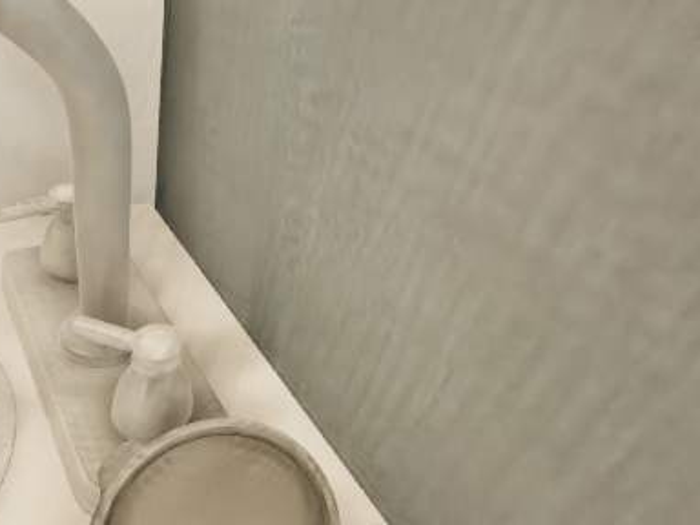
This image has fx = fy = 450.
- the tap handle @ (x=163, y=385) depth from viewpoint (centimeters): 16
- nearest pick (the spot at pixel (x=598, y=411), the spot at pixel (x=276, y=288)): spot at pixel (x=598, y=411)
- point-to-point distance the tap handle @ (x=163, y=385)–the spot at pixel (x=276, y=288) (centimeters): 8
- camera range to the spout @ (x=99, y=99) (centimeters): 13
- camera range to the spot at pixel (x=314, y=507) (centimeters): 14
